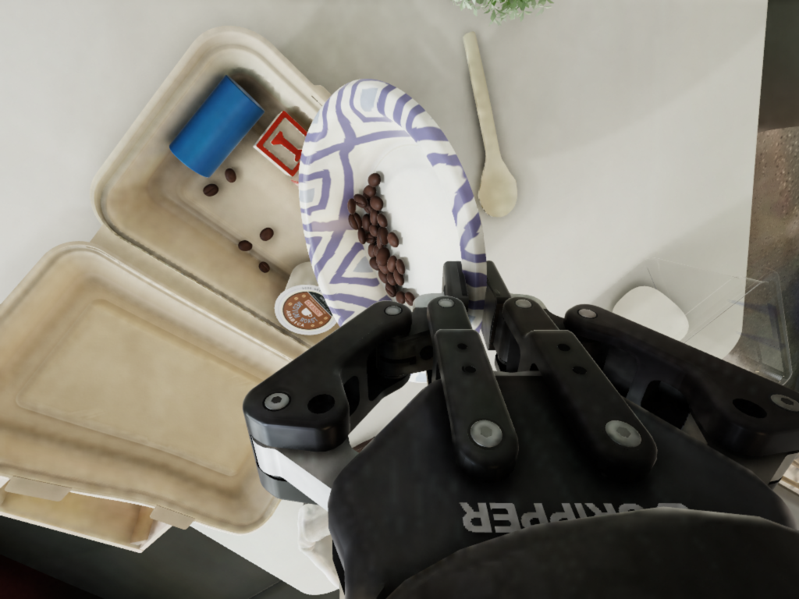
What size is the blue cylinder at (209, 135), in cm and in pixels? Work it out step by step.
Real span ~ 6.1 cm
Edge pixels: (185, 165), (246, 92)
Apparent span = sqrt((246 - 185)**2 + (165 - 92)**2) = 95 px
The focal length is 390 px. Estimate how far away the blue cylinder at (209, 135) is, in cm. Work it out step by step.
Depth = focal length * real span / apparent span = 390 * 6.1 / 95 = 25.0 cm
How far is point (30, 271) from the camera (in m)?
0.226
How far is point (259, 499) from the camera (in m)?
0.328
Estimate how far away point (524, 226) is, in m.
0.384
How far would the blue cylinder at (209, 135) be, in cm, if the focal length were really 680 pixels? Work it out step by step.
Depth = focal length * real span / apparent span = 680 * 6.1 / 95 = 43.7 cm
